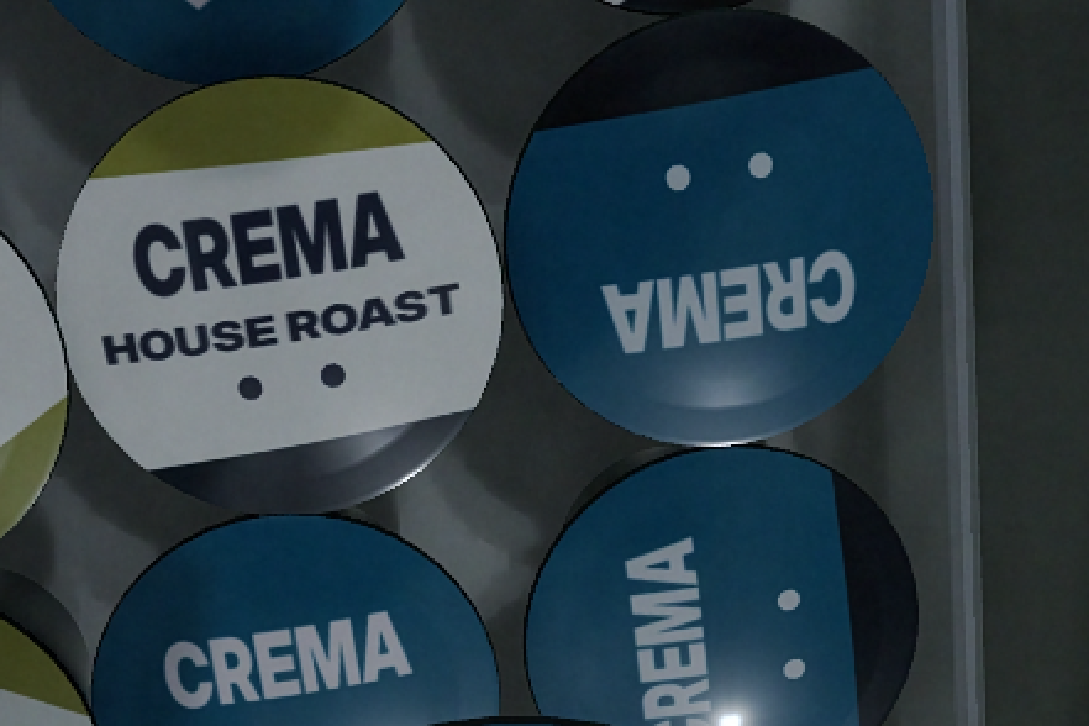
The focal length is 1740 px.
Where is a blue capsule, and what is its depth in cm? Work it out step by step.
Pixel: (771, 670)
Opposite edges: (553, 541), (908, 670)
Apparent span = sqrt((908 - 553)**2 + (670 - 541)**2) = 378 px
Actual span ~ 3.8 cm
Distance from the camera = focal length * actual span / apparent span = 1740 * 3.8 / 378 = 17.5 cm
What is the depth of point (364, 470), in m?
0.157
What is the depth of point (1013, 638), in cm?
20.2
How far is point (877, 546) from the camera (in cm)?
16.7
